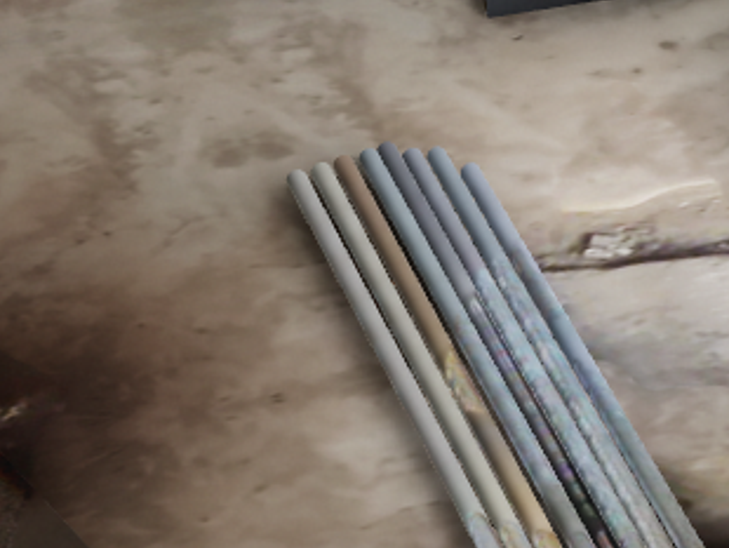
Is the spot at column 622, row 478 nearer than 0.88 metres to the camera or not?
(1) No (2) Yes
1
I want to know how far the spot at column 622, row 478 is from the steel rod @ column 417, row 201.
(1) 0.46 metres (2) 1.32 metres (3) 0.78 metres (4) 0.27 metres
4
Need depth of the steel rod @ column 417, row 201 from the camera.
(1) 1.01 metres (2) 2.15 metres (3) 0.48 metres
2
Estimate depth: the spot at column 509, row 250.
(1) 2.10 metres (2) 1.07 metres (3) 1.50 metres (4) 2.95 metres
1
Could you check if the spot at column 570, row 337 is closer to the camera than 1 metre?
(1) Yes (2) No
2
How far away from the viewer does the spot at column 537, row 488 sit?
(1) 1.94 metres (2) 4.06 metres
1
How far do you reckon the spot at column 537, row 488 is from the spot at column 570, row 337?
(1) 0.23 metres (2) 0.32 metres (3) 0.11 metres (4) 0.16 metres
3
